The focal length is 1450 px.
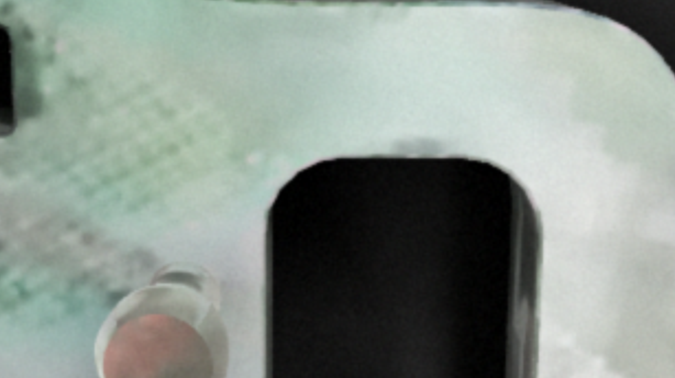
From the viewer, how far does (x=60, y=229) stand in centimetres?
14.7

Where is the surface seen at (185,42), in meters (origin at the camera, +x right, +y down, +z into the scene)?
(-0.015, -0.014, 0.144)

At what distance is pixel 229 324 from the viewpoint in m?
0.15

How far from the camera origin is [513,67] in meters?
0.14

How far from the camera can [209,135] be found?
14.5cm

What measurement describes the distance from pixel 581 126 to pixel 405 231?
0.103ft

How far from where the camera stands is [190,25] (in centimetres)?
14.4

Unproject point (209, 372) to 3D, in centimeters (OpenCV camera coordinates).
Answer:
(-1.1, 1.6, 12.4)

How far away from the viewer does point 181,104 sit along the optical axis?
0.14 m

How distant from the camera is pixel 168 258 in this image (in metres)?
0.15

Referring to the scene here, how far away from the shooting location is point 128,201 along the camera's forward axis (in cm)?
14.7

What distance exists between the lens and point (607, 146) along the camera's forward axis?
0.15 m

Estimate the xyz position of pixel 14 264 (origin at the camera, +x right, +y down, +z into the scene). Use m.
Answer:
(-0.033, 0.008, 0.148)
